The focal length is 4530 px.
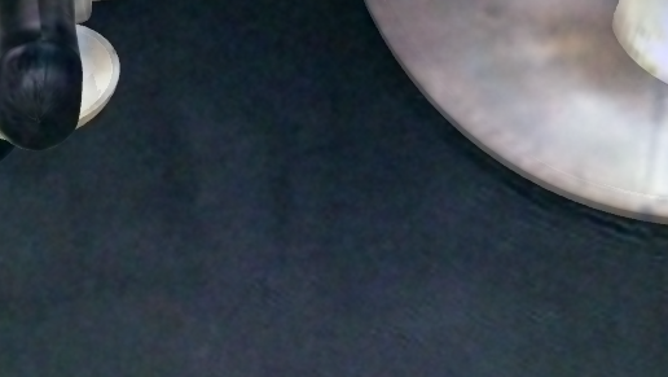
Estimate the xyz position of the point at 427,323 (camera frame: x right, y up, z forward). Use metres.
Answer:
(0.017, -0.024, 0.806)

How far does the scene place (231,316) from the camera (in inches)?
31.77

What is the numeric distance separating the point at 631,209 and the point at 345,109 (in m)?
0.055

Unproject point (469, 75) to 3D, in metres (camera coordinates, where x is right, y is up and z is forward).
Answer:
(0.024, 0.020, 0.797)

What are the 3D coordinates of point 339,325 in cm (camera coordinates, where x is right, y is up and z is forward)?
(0.1, -2.4, 80.6)

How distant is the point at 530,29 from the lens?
2.613 feet

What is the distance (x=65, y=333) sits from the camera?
0.808 metres

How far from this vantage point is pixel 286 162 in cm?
81.0

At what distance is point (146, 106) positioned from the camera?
2.664 ft

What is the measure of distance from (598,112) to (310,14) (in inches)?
2.23

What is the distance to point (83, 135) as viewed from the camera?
812mm

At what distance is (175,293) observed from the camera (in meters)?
0.808

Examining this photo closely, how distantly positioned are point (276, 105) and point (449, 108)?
33 millimetres

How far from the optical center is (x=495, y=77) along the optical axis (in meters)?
0.797

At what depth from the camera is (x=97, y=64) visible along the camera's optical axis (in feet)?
2.418
